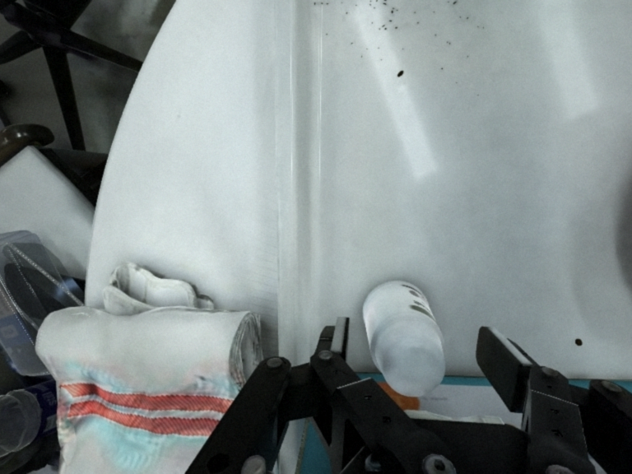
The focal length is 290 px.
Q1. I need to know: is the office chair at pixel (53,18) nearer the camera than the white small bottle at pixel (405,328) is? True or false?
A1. false

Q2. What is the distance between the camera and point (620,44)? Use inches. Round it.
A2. 6 inches from the camera.

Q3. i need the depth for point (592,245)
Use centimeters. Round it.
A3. It's 17 centimeters away.

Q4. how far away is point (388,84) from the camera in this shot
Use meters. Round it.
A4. Roughly 0.18 meters from the viewpoint.

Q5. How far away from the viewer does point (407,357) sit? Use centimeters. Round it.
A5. 13 centimeters or so.

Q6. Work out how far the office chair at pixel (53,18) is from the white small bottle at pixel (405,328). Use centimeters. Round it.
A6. Roughly 115 centimeters.

